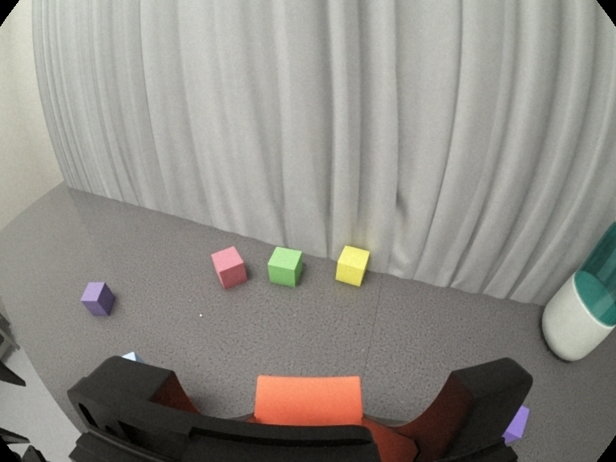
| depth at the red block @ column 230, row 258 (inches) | 19.0 |
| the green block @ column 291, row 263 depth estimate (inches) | 18.9 |
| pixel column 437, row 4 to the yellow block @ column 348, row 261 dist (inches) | 18.3 |
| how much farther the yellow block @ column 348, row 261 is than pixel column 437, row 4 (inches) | 10.8 |
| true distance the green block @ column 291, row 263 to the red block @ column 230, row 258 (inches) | 4.8 |
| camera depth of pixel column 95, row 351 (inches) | 13.2 |
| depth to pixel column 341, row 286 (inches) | 19.8 |
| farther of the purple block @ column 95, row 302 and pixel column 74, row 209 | pixel column 74, row 209 |
